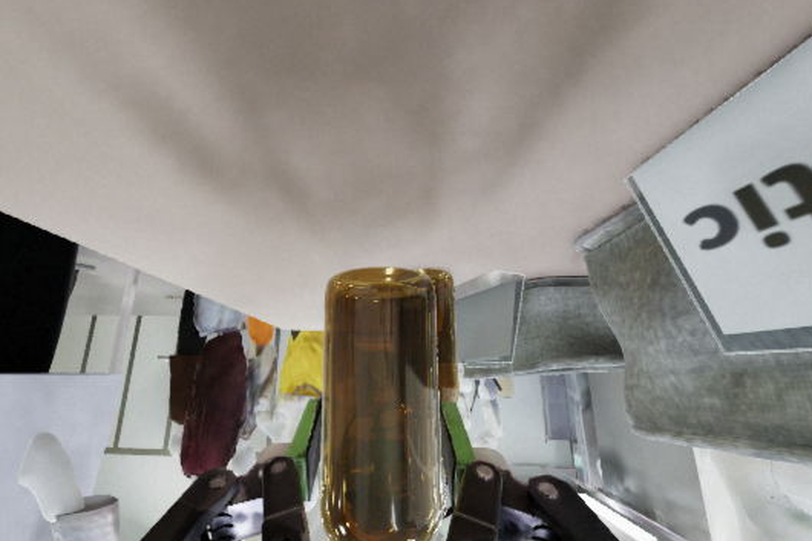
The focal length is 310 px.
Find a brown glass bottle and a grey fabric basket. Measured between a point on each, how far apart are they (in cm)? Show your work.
Brown glass bottle: at (377, 455), depth ≈ 11.3 cm
Grey fabric basket: at (811, 431), depth ≈ 9.8 cm
Offset across the image ≈ 13.8 cm
Depth offset = 11.3 − 9.8 = 1.5 cm
Total distance = √(offset across the image² + depth offset²) = √(13.8² + 1.5²) = 13.9 cm
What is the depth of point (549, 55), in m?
0.09
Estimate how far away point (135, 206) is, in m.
0.17
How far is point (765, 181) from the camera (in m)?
0.09
